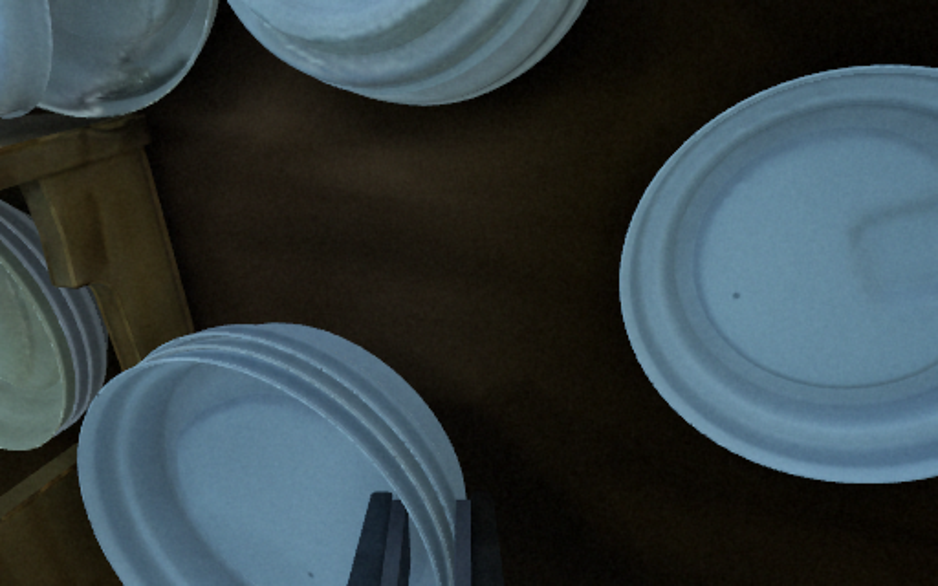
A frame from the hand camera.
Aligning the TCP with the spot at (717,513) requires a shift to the right.
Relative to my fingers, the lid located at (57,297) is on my left.
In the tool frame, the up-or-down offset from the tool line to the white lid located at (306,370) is 1.4 in up.
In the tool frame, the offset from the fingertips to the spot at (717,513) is 2.7 in right, 0.8 in down and 1.0 in forward.
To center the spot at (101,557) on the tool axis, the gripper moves 3.6 in left and 1.5 in down.
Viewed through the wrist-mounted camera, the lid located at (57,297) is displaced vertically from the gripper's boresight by 0.8 in up.
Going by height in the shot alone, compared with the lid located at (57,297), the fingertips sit lower.
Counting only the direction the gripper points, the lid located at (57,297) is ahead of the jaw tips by 2.6 in.
